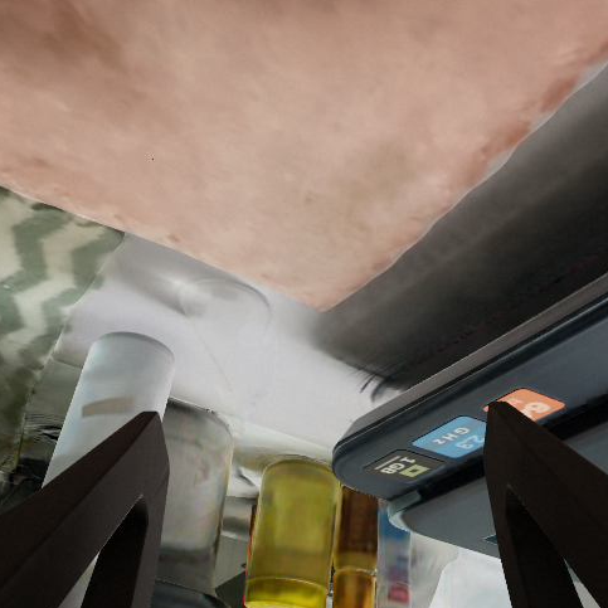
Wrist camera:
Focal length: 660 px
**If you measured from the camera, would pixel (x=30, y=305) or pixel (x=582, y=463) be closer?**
pixel (x=582, y=463)

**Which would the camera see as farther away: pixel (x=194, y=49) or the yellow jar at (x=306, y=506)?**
yellow jar at (x=306, y=506)

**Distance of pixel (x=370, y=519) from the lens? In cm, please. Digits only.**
33.2

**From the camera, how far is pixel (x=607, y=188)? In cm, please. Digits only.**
15.7

